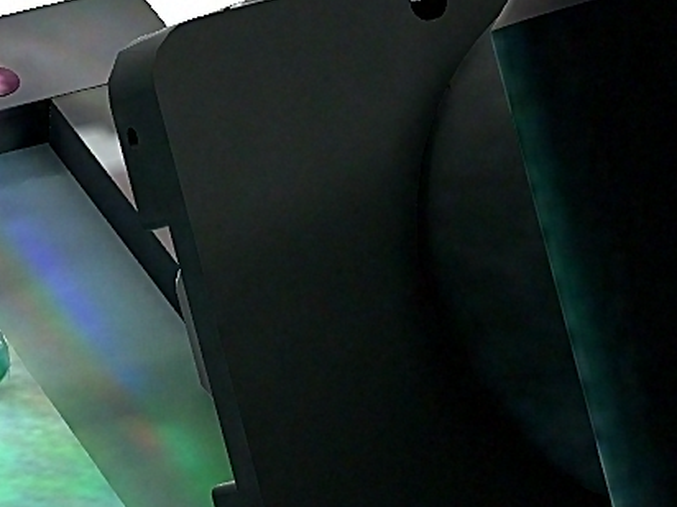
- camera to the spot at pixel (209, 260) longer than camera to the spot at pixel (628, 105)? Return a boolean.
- True
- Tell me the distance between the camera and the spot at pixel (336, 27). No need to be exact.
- ~0.54 metres.
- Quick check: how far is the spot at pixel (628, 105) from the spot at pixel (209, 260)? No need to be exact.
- ~0.11 metres.
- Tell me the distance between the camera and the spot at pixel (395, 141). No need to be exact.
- ~0.54 metres.
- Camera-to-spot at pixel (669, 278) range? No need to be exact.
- ~0.43 metres.
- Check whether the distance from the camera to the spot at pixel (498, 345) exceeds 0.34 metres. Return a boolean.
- True
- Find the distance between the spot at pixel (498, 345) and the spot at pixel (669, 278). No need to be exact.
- ~0.10 metres.
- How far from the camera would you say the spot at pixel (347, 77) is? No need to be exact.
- ~0.54 metres.
